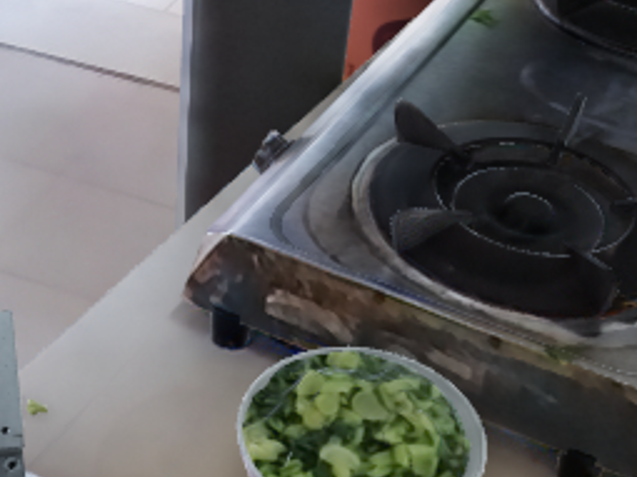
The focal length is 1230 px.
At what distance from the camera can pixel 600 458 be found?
83.0cm

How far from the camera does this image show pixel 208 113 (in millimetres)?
1283

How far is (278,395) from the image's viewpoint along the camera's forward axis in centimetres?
79.4

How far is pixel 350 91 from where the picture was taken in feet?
3.475

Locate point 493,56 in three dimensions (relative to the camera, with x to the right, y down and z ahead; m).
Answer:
(0.157, -0.163, 1.132)

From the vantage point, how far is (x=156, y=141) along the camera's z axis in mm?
2394

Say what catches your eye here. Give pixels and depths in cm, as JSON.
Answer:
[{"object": "chopped greens", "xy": [353, 415], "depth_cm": 75.6}]

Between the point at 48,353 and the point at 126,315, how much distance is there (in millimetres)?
72

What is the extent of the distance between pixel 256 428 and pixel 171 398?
5.30 inches

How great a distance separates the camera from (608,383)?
2.611 feet

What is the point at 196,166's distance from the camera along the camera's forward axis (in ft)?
4.337

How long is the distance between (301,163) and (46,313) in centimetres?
110.0

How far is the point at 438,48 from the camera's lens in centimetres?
113.3

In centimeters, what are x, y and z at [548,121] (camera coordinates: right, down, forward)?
(19.1, -9.7, 105.0)

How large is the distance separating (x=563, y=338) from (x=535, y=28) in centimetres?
44.7
